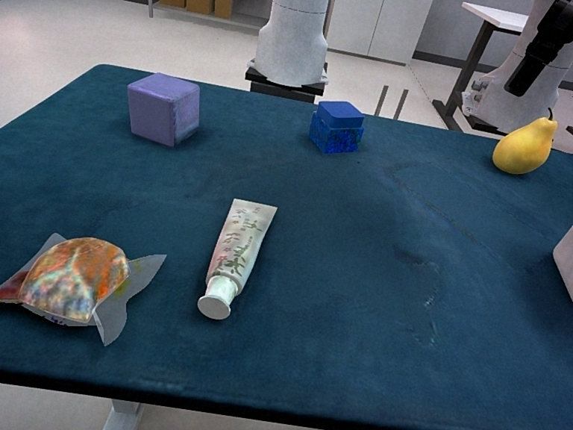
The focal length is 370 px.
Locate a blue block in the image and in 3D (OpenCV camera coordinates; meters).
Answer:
[335,134], at (0.076, -0.126, 0.578)

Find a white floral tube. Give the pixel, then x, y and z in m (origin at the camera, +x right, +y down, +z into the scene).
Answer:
[233,239], at (-0.053, 0.024, 0.375)

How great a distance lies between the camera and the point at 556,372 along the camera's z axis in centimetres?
34.4

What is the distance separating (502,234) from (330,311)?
0.981ft

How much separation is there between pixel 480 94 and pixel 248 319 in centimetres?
79.6

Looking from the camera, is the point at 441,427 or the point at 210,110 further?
the point at 210,110

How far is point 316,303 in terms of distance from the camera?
358mm

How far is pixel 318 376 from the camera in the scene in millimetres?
301

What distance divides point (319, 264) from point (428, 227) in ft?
0.585

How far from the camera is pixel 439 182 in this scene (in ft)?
1.923

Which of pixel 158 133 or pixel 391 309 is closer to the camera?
pixel 391 309

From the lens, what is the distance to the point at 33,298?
0.949 feet

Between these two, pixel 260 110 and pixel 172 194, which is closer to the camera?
pixel 172 194

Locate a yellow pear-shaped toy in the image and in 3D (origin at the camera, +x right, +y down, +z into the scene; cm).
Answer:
(523, 154), at (39.1, -9.9, 61.3)

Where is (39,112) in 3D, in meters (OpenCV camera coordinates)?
(-0.362, -0.150, 0.544)

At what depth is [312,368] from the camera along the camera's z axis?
306 mm

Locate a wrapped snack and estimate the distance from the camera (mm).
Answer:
[81, 269], 307 mm

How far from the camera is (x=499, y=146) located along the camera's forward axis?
2.117ft

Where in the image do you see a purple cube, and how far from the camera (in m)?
(172, 104), 0.488 m

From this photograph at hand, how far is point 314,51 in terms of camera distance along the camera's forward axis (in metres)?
0.768

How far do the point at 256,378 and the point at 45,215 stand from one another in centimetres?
27.8

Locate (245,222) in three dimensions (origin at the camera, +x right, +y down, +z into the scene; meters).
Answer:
(-0.046, 0.008, 0.410)
